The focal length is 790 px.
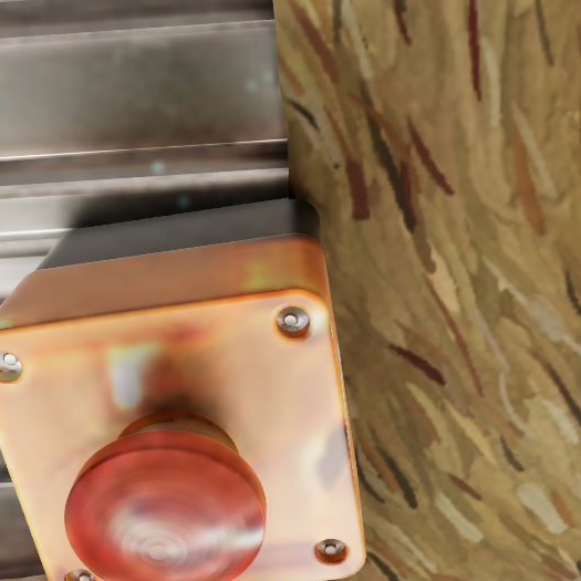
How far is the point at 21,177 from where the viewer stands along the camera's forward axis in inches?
8.95

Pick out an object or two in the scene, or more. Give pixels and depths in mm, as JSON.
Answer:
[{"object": "orange-topped button box", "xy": [125, 394], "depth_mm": 166}]

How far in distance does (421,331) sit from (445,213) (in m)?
0.04

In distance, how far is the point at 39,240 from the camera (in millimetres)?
225

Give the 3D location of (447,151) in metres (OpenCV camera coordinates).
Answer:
(0.042, -0.037, 0.208)

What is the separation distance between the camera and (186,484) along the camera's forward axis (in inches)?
5.64

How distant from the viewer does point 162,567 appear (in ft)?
0.48

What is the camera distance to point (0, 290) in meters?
0.23

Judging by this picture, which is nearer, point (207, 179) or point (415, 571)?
point (207, 179)

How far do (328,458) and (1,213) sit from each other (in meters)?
0.12

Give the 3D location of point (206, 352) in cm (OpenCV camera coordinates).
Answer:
(-1.7, 1.3, 16.2)

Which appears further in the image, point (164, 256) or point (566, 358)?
point (566, 358)

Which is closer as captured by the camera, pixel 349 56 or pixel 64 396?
pixel 64 396

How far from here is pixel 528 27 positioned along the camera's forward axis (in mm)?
196

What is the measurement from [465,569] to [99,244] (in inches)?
6.42

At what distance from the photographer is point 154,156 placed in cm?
22.4

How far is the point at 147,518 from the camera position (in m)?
0.14

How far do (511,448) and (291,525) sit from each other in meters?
0.10
